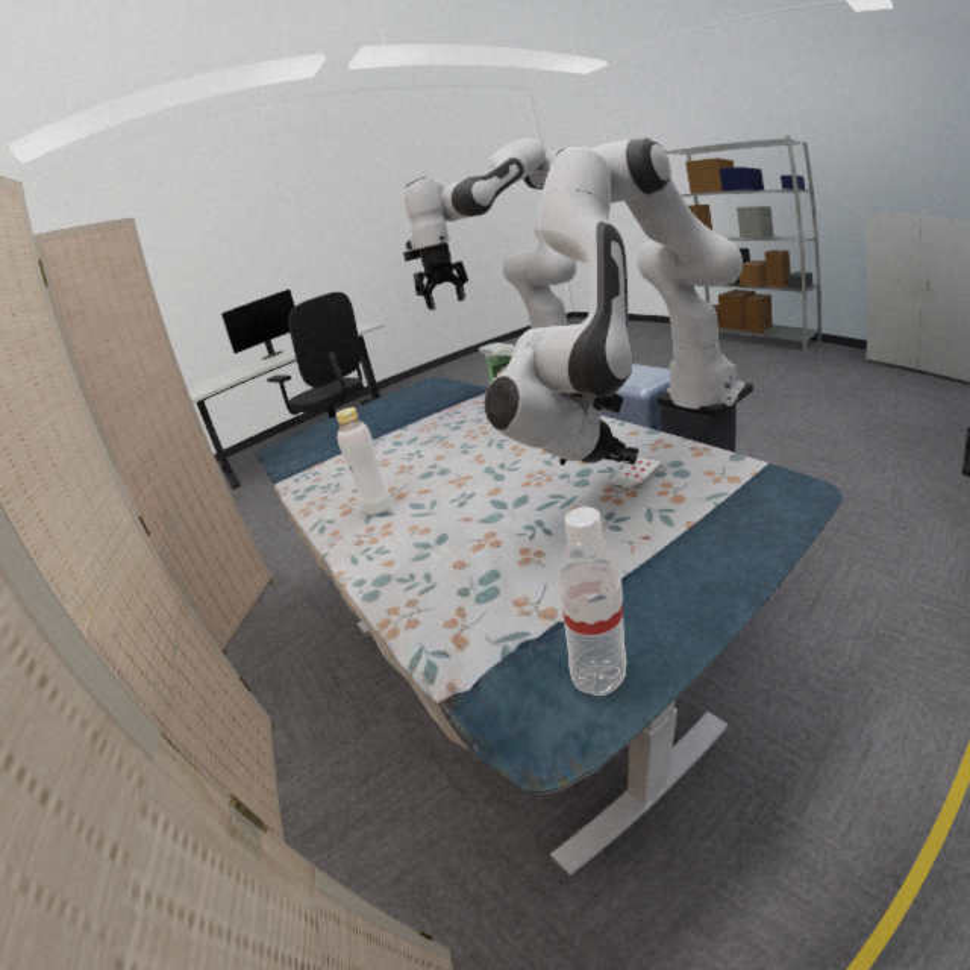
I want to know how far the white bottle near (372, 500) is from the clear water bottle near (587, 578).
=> 61.2 centimeters
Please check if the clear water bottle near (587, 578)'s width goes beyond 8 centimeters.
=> No
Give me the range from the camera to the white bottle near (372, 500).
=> 95.1 centimeters
